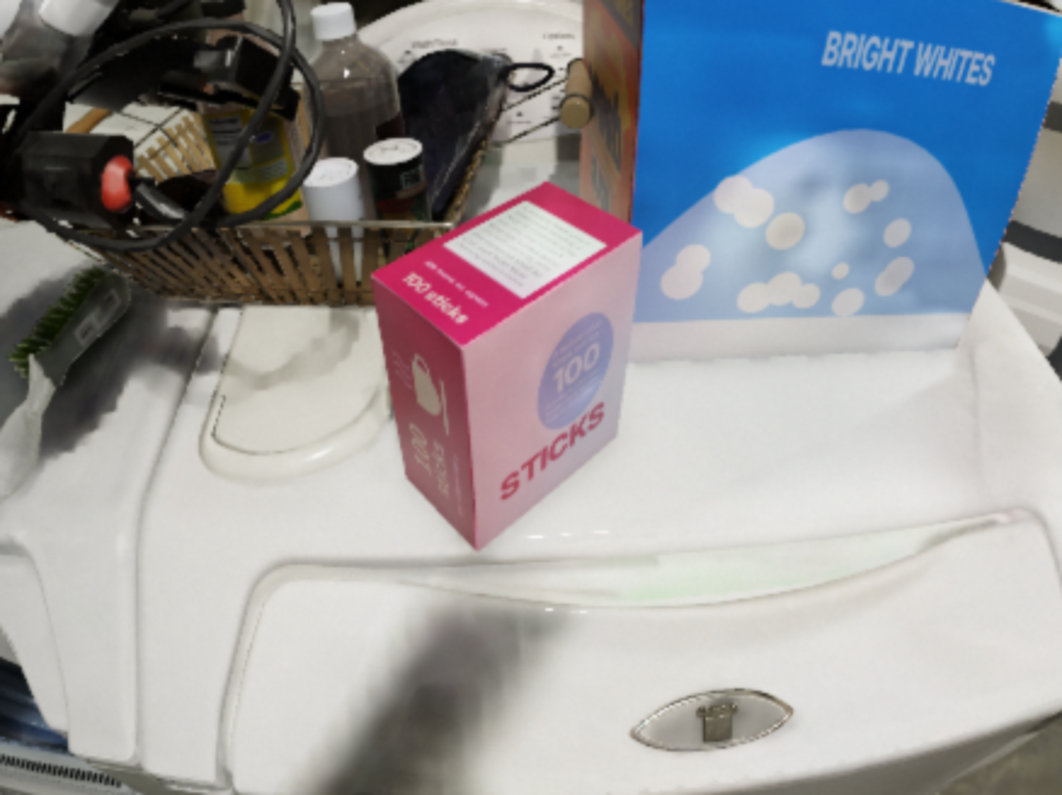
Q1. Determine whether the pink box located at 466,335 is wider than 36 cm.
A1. no

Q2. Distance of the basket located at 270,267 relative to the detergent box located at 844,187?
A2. 38.1 cm

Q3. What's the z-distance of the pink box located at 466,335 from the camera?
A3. 27.2 cm

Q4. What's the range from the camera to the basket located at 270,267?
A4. 48.0 cm

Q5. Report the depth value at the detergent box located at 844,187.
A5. 35.8 cm

